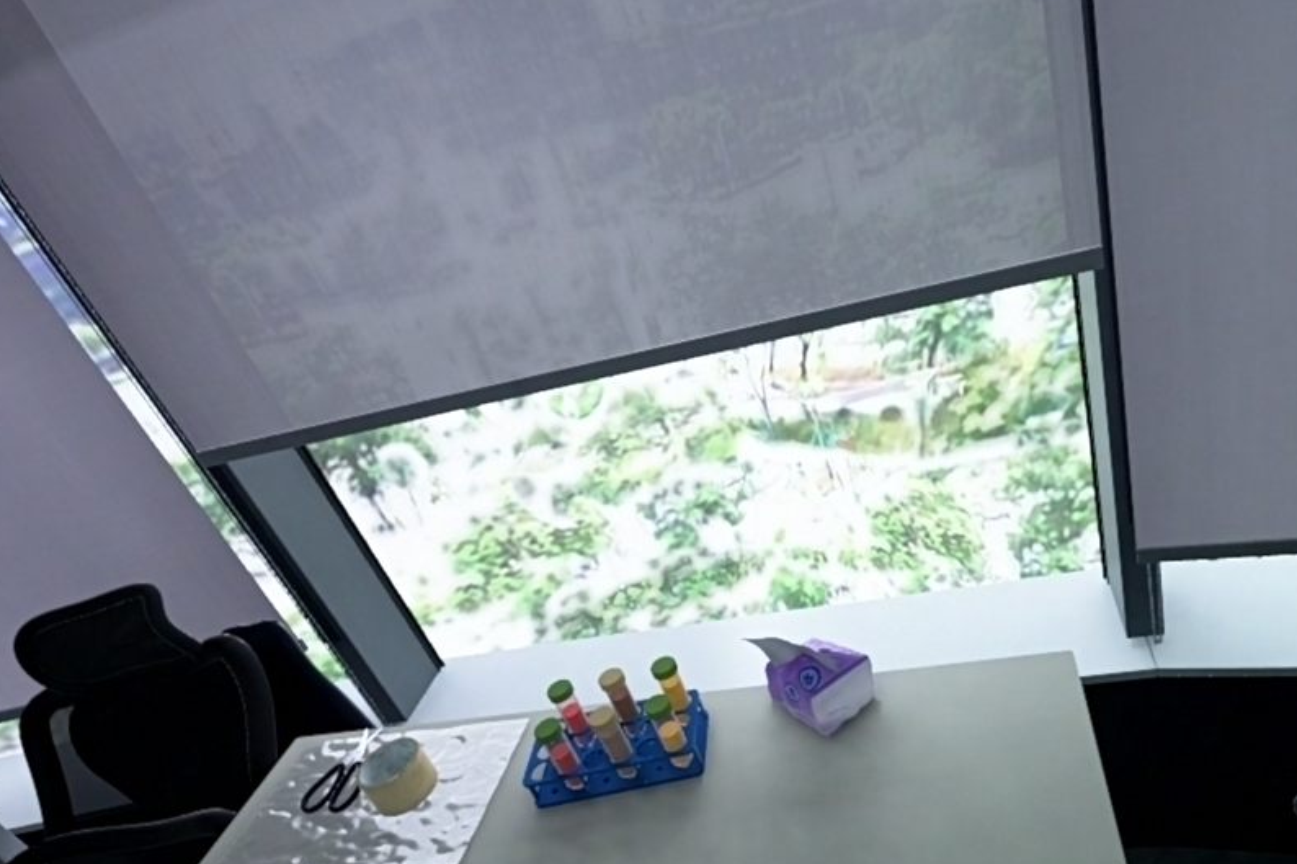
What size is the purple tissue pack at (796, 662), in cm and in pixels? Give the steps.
Physical size: about 15.9 cm
Edges: (761, 638), (862, 706)
Size in the image = sqrt((862 - 761)^2 + (706 - 638)^2) = 122 px
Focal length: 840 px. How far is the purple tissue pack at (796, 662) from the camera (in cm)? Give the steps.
Distance from the camera = focal length * physical size / size in the image = 840 * 15.9 / 122 = 109.5 cm
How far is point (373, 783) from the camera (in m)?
1.154
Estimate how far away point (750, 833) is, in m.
0.948
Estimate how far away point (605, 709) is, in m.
1.020
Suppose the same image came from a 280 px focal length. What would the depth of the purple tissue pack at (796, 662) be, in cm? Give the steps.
Distance from the camera = focal length * physical size / size in the image = 280 * 15.9 / 122 = 36.5 cm
